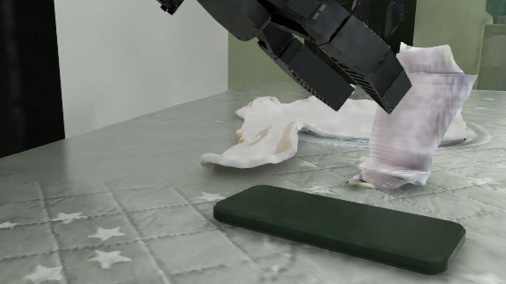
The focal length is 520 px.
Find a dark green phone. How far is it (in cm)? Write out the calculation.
Pixel: (346, 234)
Edge pixels: (216, 203), (458, 251)
Size in pixels = √((458 − 216)² + (251 − 203)²) = 247 px
Physical size ≈ 15.7 cm
Depth = focal length × physical size ÷ size in pixels = 520 × 15.7 ÷ 247 = 33.1 cm
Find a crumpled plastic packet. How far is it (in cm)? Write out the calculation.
Pixel: (447, 89)
Edge pixels: (387, 190), (445, 44)
Size in pixels = √((445 − 387)² + (190 − 44)²) = 157 px
Physical size ≈ 13.2 cm
Depth = focal length × physical size ÷ size in pixels = 520 × 13.2 ÷ 157 = 43.7 cm
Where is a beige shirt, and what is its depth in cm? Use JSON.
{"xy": [261, 116], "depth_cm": 74.1}
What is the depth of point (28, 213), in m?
0.364
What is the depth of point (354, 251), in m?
0.298
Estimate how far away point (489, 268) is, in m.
0.291
